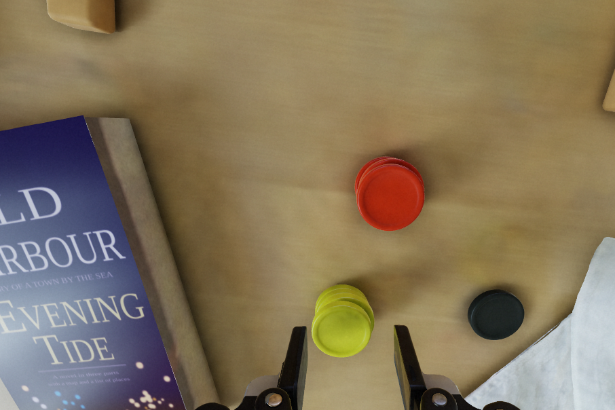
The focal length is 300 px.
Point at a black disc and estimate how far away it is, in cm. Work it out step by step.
Pixel: (487, 312)
Edge pixels: (476, 333), (514, 296)
Size in pixels = sqrt((514 - 476)^2 + (333 - 296)^2) = 53 px
True size: about 3.1 cm
Distance from the camera = focal length * true size / size in pixels = 300 * 3.1 / 53 = 17.5 cm
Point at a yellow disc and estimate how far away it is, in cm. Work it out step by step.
Pixel: (348, 320)
Edge pixels: (311, 328), (371, 328)
Size in pixels = 371 - 311 = 60 px
True size: about 3.1 cm
Distance from the camera = focal length * true size / size in pixels = 300 * 3.1 / 60 = 15.5 cm
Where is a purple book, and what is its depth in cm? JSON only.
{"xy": [89, 345], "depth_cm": 15.6}
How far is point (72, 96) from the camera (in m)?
0.152
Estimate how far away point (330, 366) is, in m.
0.194
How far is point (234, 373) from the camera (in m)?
0.195
